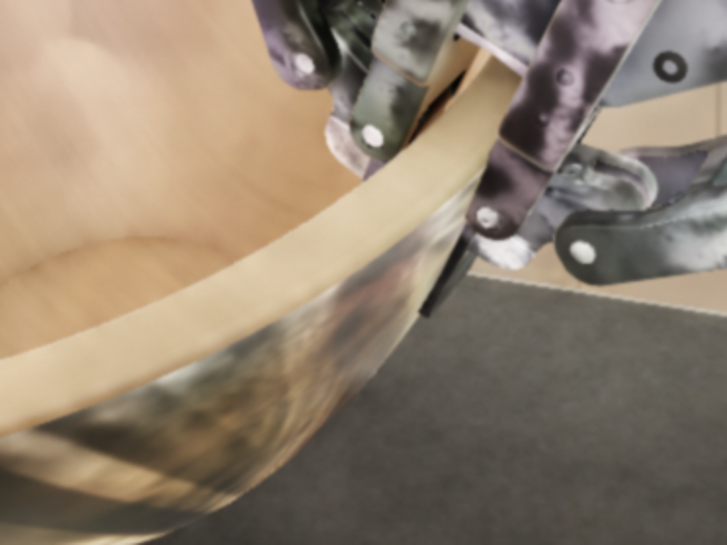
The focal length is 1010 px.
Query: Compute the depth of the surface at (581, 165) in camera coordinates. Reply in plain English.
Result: Along the camera's viewing axis, the surface at (581, 165) is 189 millimeters out.
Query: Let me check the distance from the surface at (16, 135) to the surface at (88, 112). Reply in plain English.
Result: The distance separating the surface at (16, 135) and the surface at (88, 112) is roughly 29 millimeters.
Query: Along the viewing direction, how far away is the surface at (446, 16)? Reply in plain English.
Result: The camera is separated from the surface at (446, 16) by 160 millimeters.
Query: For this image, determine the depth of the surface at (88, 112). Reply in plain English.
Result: The estimated depth of the surface at (88, 112) from the camera is 393 millimeters.
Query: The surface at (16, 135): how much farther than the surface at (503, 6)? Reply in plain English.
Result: The surface at (16, 135) is farther from the camera than the surface at (503, 6) by 229 millimeters.
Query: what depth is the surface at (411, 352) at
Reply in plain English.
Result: The distance between the lens and the surface at (411, 352) is 477 millimeters.
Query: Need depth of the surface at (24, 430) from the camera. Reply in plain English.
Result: The camera sees the surface at (24, 430) at a depth of 147 millimeters.
